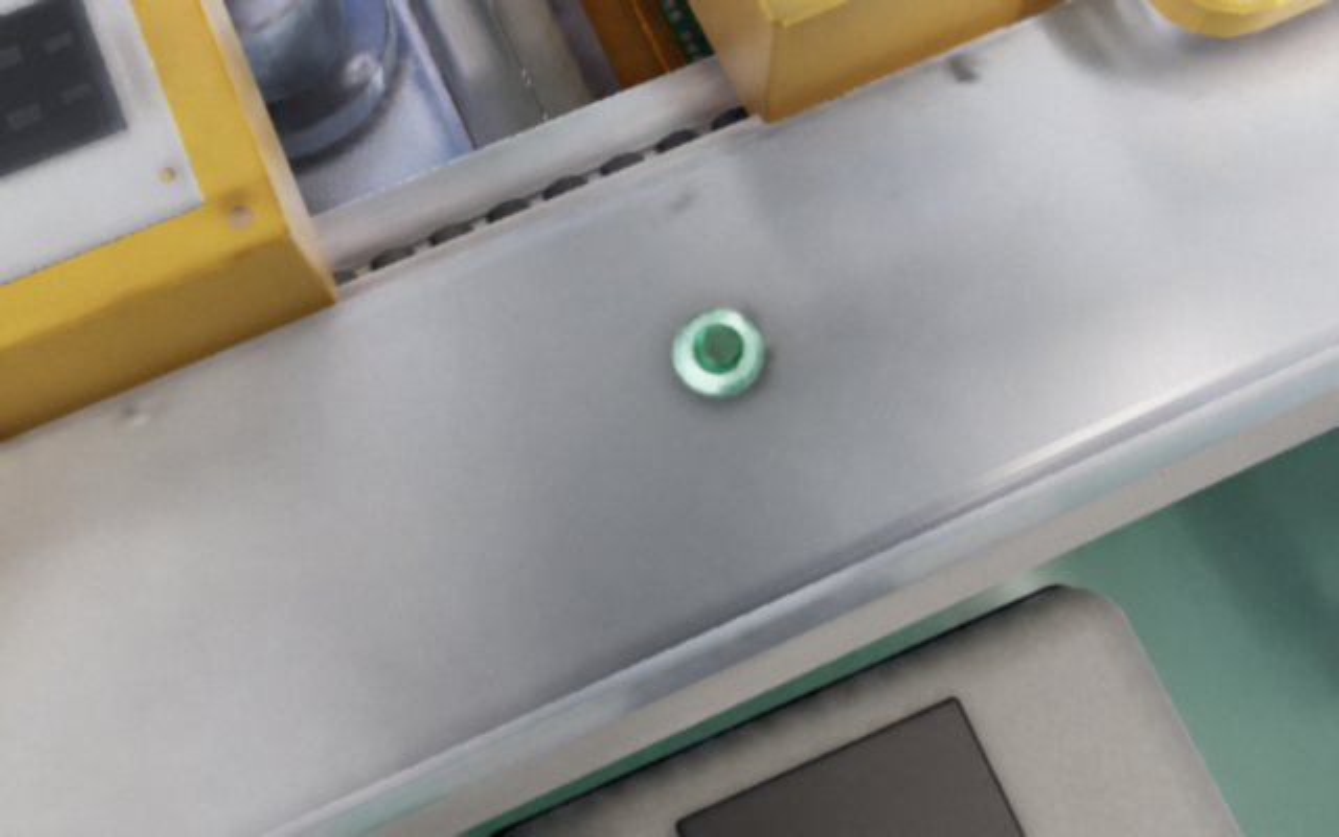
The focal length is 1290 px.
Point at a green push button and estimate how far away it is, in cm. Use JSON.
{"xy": [727, 350], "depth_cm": 29.1}
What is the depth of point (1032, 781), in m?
0.82
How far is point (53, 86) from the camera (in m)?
0.28
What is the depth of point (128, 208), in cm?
27.2
